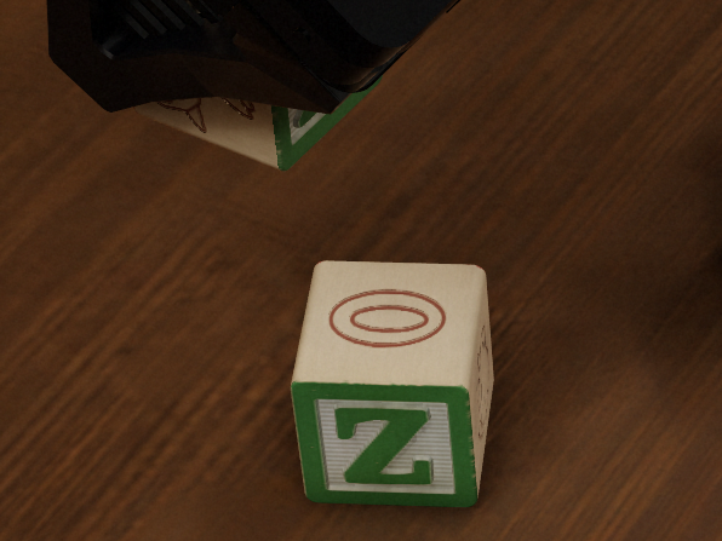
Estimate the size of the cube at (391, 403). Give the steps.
Physical size ~ 4.2 cm
Opposite edges: (389, 504), (395, 262)
Apparent size = sqrt((395 - 389)**2 + (504 - 262)**2) = 242 px
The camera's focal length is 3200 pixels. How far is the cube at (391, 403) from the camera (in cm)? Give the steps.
Depth = focal length * physical size / apparent size = 3200 * 4.2 / 242 = 55.5 cm
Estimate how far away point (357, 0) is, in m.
0.430
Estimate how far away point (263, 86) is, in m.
0.474
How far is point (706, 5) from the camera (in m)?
0.651
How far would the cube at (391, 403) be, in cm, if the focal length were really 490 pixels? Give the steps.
Depth = focal length * physical size / apparent size = 490 * 4.2 / 242 = 8.5 cm
